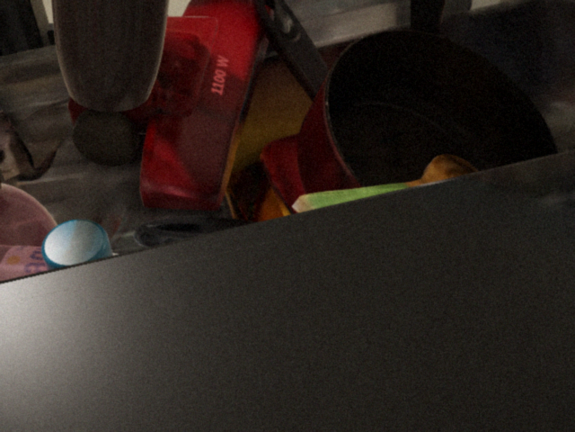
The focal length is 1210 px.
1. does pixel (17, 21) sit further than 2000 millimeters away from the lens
no
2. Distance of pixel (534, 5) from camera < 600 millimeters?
no
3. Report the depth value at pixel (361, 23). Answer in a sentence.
It's about 1004 millimeters away.
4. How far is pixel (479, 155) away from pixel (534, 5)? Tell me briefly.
approx 142 millimeters
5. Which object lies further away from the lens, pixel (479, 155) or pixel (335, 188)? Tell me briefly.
Looks like pixel (479, 155).
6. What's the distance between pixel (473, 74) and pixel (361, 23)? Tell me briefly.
Looks like 115 millimeters.
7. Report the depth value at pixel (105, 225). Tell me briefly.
Roughly 877 millimeters from the viewpoint.
